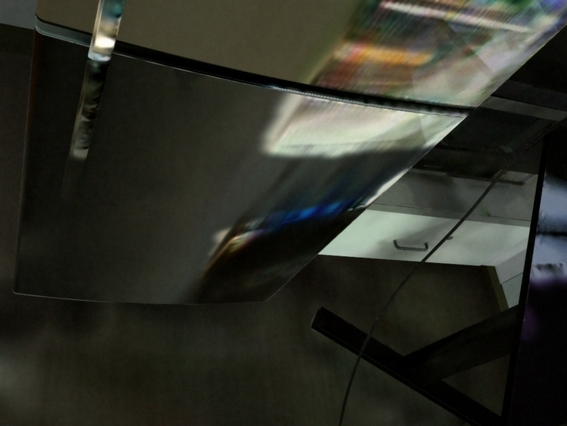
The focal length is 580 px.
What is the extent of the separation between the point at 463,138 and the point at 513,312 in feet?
1.38

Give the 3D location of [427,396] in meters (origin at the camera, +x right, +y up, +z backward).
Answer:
(0.381, -0.485, -1.540)

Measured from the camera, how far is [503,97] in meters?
1.25

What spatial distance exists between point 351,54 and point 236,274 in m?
0.69

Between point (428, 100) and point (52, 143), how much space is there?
51.8 centimetres

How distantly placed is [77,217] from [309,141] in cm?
41.7

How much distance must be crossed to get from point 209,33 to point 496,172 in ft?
3.70

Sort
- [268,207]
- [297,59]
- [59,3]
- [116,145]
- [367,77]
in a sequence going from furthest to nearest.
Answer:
[268,207] > [116,145] > [367,77] > [297,59] > [59,3]

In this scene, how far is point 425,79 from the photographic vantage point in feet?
2.48

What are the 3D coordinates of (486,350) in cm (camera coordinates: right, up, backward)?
(45.1, -30.5, -129.6)

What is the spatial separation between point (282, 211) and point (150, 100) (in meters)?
0.37

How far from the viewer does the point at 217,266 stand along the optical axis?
1.21 m

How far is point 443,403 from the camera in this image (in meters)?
1.53

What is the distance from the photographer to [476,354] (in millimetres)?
1322

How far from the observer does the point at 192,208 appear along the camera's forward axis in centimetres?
97.8

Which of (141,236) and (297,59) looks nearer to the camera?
(297,59)

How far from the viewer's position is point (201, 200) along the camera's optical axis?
0.96 metres

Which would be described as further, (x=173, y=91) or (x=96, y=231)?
(x=96, y=231)

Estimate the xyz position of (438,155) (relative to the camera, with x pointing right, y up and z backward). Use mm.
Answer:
(380, 142, -1431)

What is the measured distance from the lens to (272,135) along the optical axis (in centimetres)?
81.7

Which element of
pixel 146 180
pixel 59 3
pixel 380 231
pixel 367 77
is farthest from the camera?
pixel 380 231

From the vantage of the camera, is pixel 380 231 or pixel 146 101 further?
pixel 380 231

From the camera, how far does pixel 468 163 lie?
1.49 m
